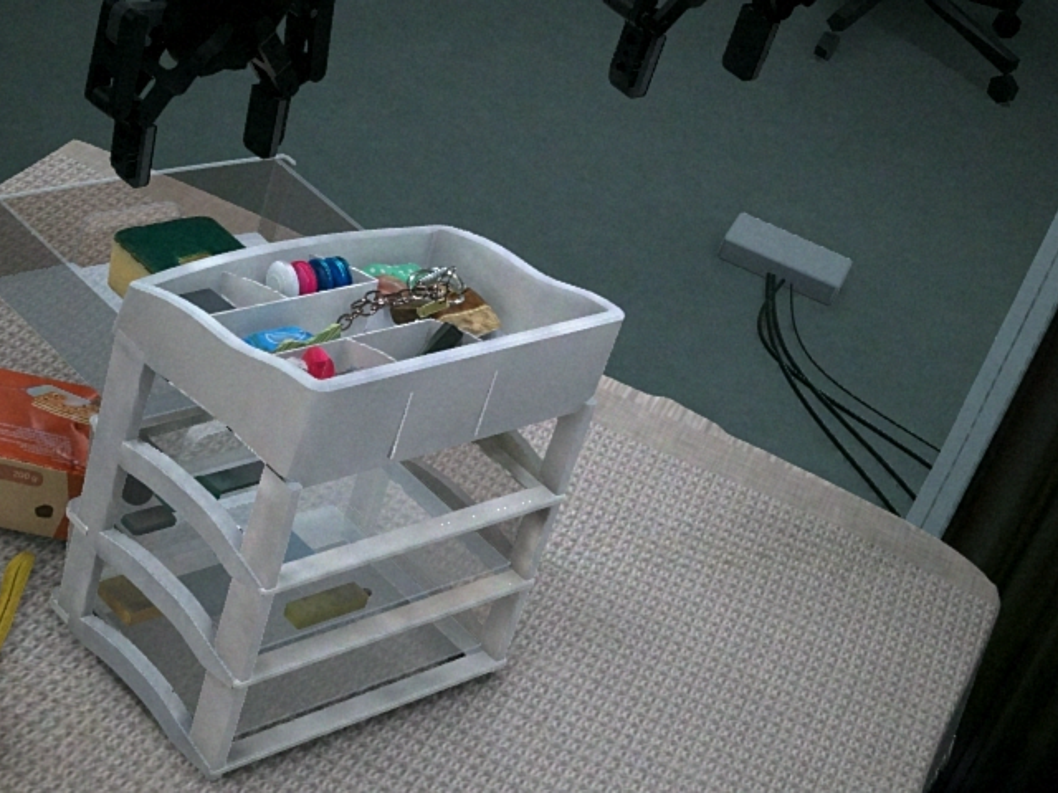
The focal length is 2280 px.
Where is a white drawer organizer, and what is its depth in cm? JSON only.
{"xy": [214, 595], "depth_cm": 113.2}
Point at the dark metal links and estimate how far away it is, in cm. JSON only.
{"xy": [352, 306], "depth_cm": 115.8}
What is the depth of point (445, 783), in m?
1.206
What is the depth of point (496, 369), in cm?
111.5
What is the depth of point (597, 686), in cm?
131.4
